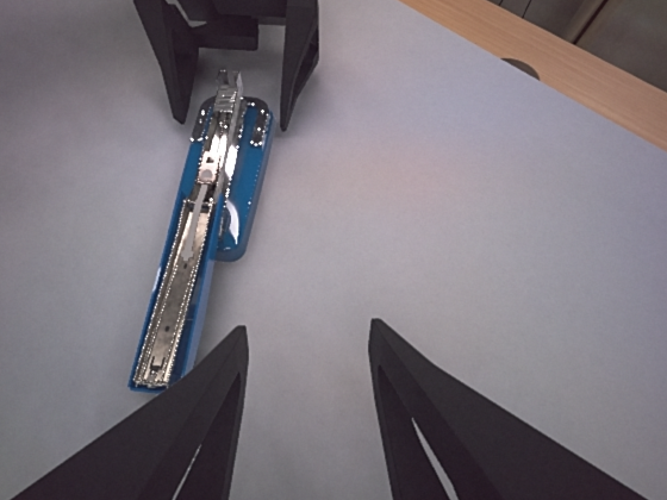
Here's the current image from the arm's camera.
In terms of distance from the camera, by what margin does pixel (538, 77) exceed pixel (585, 332)?
Something like 4.8 inches.
Work out how far the blue stapler @ (197, 229) is from the camera's viewpoint.
Roughly 7.6 inches from the viewpoint.
Given pixel (491, 393) and pixel (228, 39), return the one closer to the camera.
Pixel (491, 393), by the look of it.
Estimate how far pixel (235, 420) lies from the blue stapler @ (197, 229) in the physical scene.
It's about 5.1 inches.
